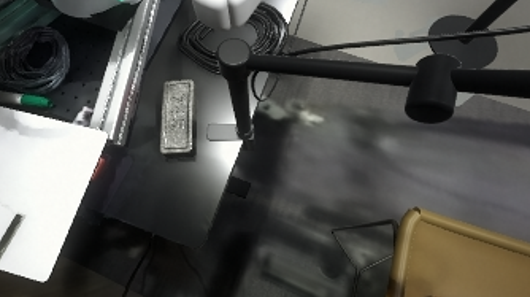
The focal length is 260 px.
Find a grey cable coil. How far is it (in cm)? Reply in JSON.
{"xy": [59, 70], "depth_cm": 44.6}
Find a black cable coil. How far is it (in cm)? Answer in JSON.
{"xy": [268, 18], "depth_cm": 48.8}
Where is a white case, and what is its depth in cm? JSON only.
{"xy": [227, 3], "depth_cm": 41.7}
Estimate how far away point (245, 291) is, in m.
1.105
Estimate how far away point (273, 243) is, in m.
1.165
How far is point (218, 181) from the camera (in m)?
0.410
